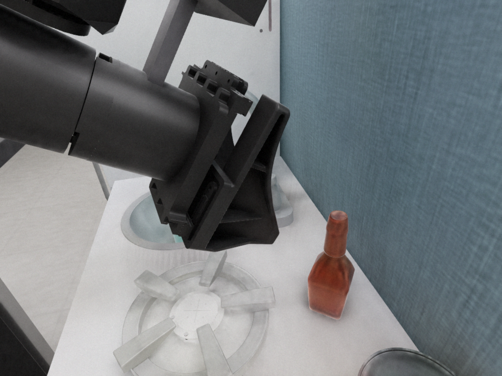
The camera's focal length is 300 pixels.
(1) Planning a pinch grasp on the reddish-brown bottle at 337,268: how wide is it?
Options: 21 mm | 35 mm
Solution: 35 mm
